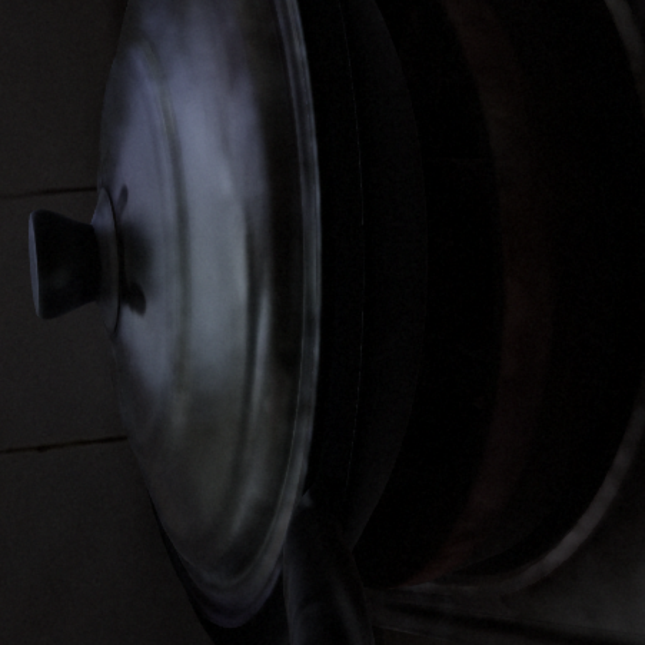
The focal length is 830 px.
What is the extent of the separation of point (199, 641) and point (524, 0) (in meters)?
0.345

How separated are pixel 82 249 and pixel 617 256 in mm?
179

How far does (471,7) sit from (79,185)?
0.300 m

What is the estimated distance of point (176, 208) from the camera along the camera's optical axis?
25.6 cm

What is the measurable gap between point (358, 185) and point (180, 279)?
72 mm

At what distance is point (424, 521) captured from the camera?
0.942 ft

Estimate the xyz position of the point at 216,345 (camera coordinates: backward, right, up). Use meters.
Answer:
(-0.246, -0.032, -0.007)

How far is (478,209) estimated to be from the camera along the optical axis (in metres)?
0.315

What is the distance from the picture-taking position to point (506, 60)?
0.239 m

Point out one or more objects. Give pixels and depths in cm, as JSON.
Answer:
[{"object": "steel domed lid", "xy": [252, 158], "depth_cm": 22.8}]

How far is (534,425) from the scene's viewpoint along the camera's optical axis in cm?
24.0

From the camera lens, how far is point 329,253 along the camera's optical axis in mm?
207

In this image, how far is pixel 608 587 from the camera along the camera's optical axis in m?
0.244

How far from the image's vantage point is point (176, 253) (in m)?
0.256

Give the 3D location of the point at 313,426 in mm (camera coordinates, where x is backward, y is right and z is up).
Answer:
(-214, -3, -27)
